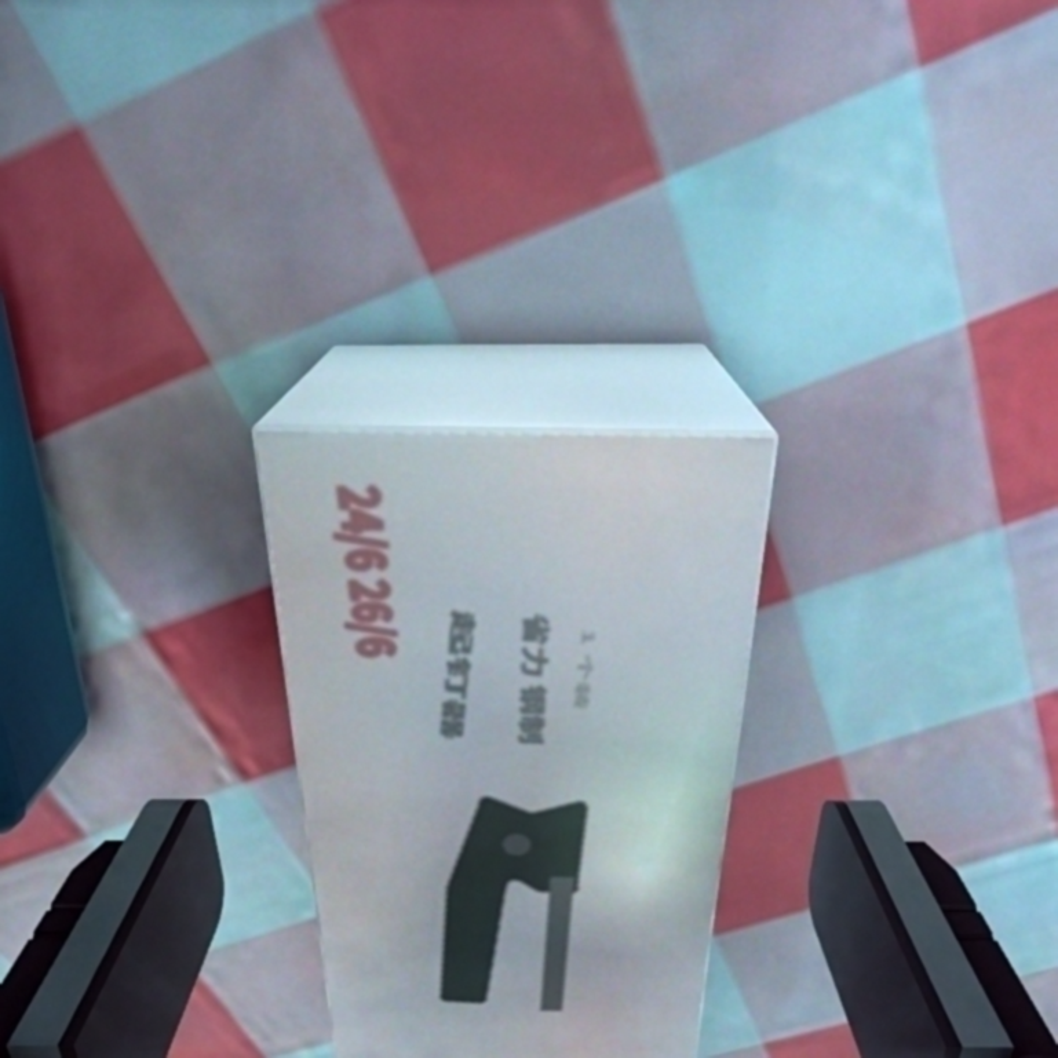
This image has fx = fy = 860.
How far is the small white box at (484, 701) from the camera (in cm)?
11.7
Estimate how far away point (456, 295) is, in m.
0.142
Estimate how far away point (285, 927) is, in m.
0.202
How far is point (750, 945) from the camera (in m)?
0.204
